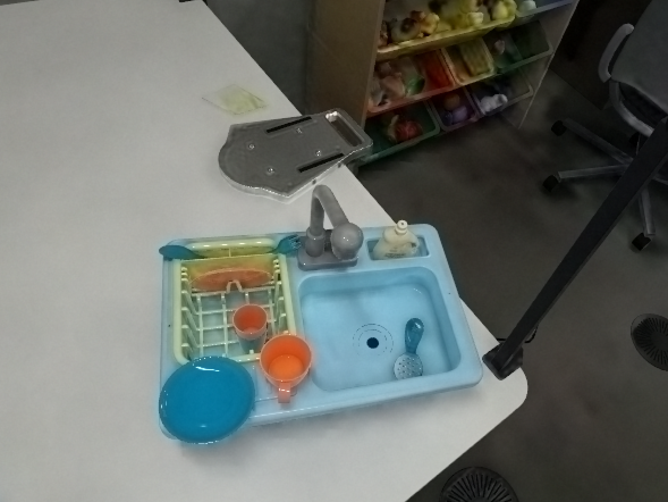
Q1. What is the distance between the spot at (217, 426) and the sticky note near (237, 99), measured point to point? Reply in plain English.
A1. It comes to 687 mm.

Q2. Is the yellow-green dish rack near (251, 259) or the blue plate near (186, 406) the nearer one? Reply in plain English.
A2. The blue plate is closer.

Q3. The grey mounting plate near (280, 158) is how far from the camera? Reply in plain English.
A3. About 954 mm from the camera.

Q4. At what distance from the camera does the large orange cup near (292, 357) appear? Reply in plain English.
A4. 640 mm from the camera.

Q5. quick check: the spot at (176, 307) or the sticky note near (237, 99) closer to cam? Reply in plain English.
A5. I'd say the spot at (176, 307).

Q6. how far away is the spot at (551, 319) from the camera in this shot
Reply in plain English.
A6. I'd say 1575 mm.

Q7. Does the spot at (651, 315) or the spot at (217, 426) sit farther from the camera? Reply in plain English.
A7. Looks like the spot at (651, 315).

